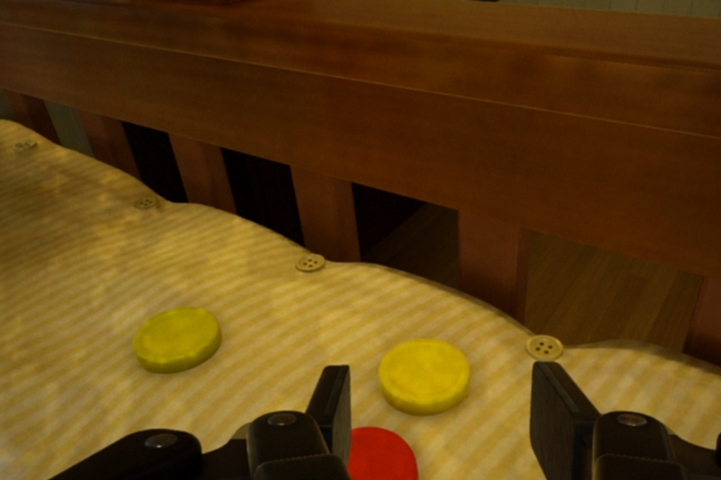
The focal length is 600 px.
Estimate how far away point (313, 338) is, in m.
0.235
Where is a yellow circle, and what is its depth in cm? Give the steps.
Pixel: (435, 377)
Edges: (378, 377), (470, 377)
Span in pixels = 470 - 378 = 92 px
Physical span ≈ 3.1 cm
Distance from the camera = focal length · physical span / span in pixels = 600 · 3.1 / 92 = 20.2 cm
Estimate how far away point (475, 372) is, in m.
0.215
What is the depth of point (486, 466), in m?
0.184
